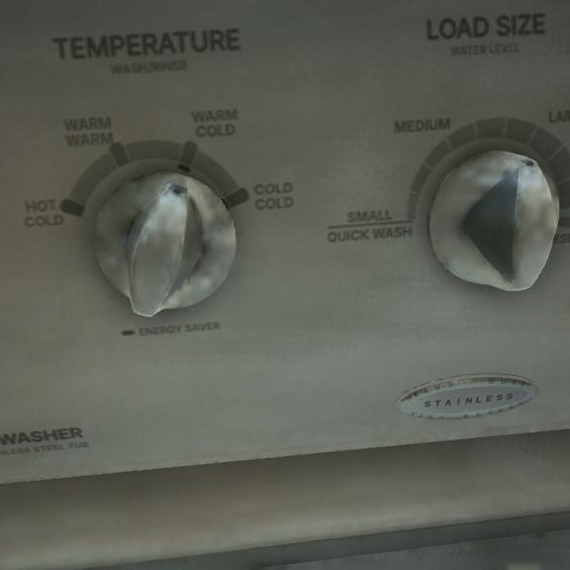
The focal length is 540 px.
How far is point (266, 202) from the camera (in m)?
0.15
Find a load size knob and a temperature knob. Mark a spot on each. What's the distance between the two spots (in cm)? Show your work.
Load size knob: at (527, 208), depth ≈ 13.6 cm
Temperature knob: at (186, 234), depth ≈ 13.4 cm
Gap across the image ≈ 8.6 cm
Depth gap = 13.6 − 13.4 = 0.2 cm
Straight-line distance = √(gap across the image² + depth gap²) = √(8.6² + 0.2²) = 8.6 cm
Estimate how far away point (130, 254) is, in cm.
14.1
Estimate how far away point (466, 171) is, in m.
0.15
